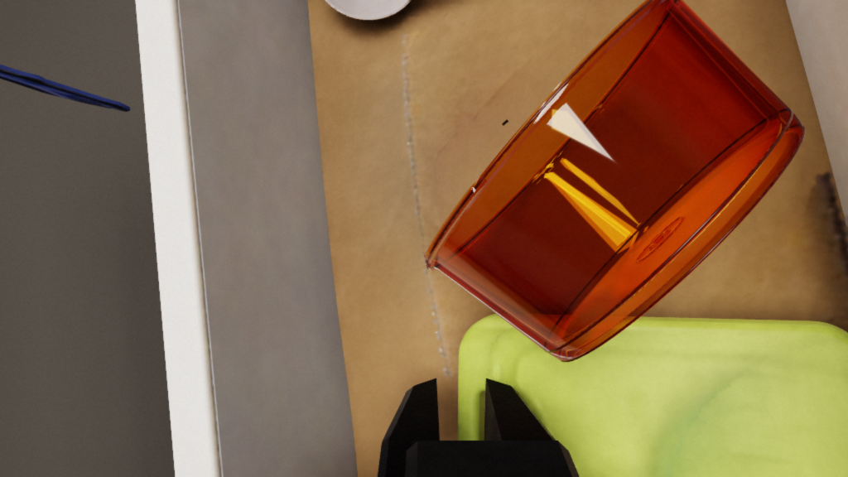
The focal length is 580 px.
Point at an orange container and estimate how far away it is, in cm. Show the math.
Position in the image: (547, 258)
Edges: (492, 310), (742, 60)
Span in pixels = √((742 − 492)² + (310 − 60)²) = 354 px
Physical span ≈ 6.9 cm
Depth = focal length × physical span ÷ span in pixels = 580 × 6.9 ÷ 354 = 11.3 cm
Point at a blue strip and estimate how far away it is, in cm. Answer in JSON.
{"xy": [65, 91], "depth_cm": 21.8}
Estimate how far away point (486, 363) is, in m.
0.18
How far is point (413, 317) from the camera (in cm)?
19.4
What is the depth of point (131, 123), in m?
1.20
